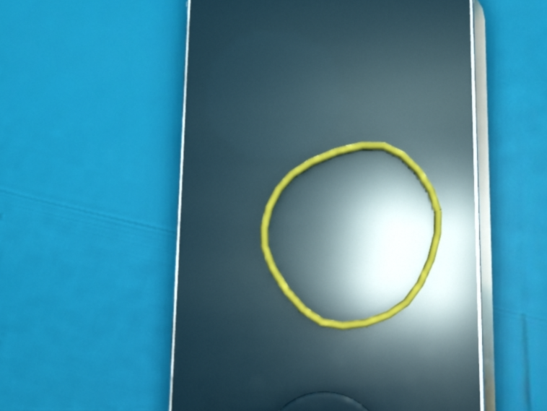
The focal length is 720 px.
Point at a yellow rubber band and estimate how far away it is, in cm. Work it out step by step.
Pixel: (282, 185)
Endpoints: (277, 283), (432, 186)
Span in pixels = √((432 − 277)² + (283 − 186)²) = 183 px
Actual span ≈ 4.5 cm
Distance from the camera = focal length × actual span / span in pixels = 720 × 4.5 / 183 = 17.7 cm
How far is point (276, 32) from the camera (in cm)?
18.8
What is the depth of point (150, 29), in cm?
20.7
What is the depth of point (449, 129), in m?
0.181
